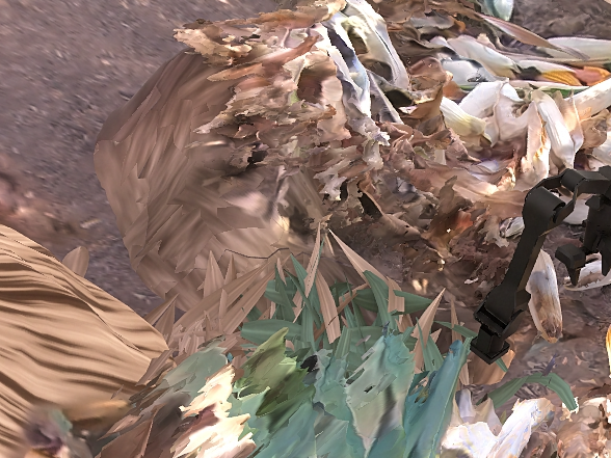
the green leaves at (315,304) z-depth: 11 ft
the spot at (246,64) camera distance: 11 ft
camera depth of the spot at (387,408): 9 ft
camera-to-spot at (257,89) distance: 11 ft
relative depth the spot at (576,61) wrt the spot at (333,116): 2 ft
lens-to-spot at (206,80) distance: 12 ft
